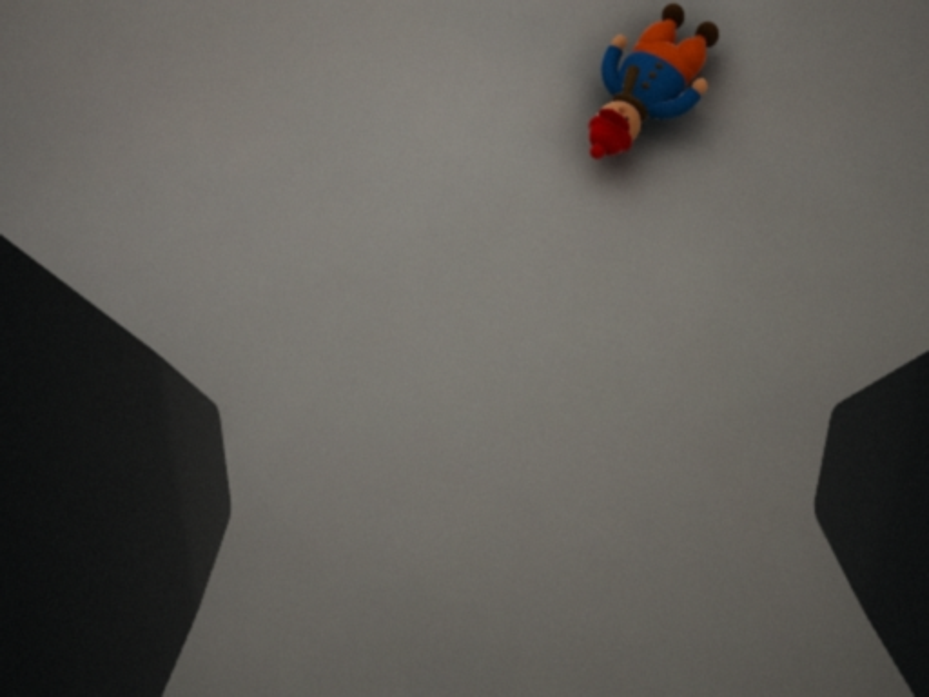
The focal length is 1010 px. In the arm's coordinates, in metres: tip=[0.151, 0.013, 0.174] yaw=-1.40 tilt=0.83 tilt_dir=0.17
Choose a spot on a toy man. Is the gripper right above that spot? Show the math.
Toy man: pixel (643, 86)
Going straight down, the gripper lands at: (493, 594)
Gap right in the image ≈ 0.032 m
Gap up in the image ≈ 0.106 m
Image right, in the arm's axes = (cos(yaw), sin(yaw)) = (cos(-1.40), sin(-1.40)) = (0.170, -0.985)
Image up, in the arm's axes = (-sin(yaw), cos(yaw)) = (0.985, 0.170)
Move = gap right × image right + gap up × image up = 0.032 × (0.170, -0.985) + 0.106 × (0.985, 0.170) = (0.110, -0.013) m
Target = tip + move = (0.151, 0.013) + (0.110, -0.013) = (0.261, 0.000) m
Length of the move = √(0.110² + (-0.013)²) = 0.111 m
Lined up (within 0.02 m)? 0.111 ≥ 0.02, so no
